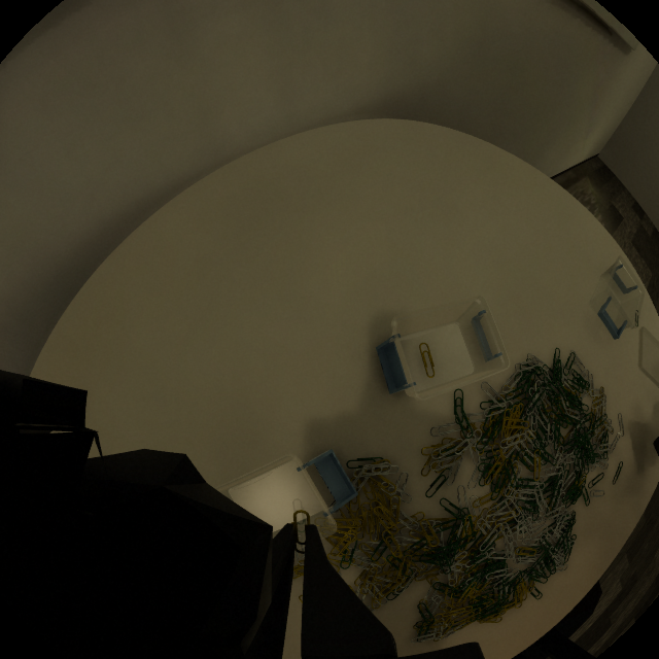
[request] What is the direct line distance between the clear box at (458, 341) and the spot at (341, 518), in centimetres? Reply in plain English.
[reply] My estimate is 17.1 centimetres.
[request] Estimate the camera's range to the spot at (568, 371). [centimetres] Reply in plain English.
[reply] Close to 21.8 centimetres.
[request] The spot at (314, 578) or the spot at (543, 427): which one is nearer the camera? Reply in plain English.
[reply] the spot at (314, 578)
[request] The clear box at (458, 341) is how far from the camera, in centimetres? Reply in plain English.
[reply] About 23.0 centimetres from the camera.
